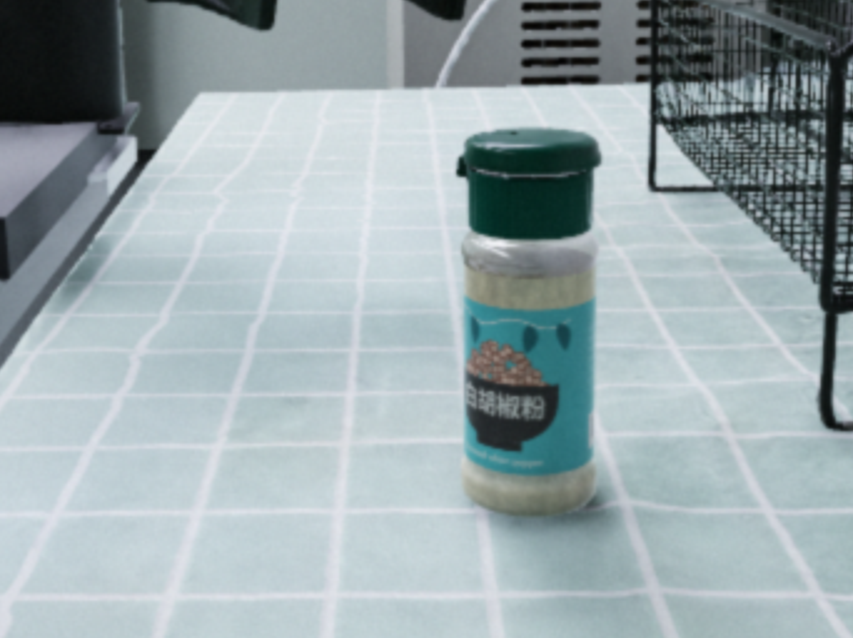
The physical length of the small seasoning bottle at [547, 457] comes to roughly 76 mm.
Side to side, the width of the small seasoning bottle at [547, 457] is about 36 mm.
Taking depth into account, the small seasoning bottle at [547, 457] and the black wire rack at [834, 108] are 135 mm apart.
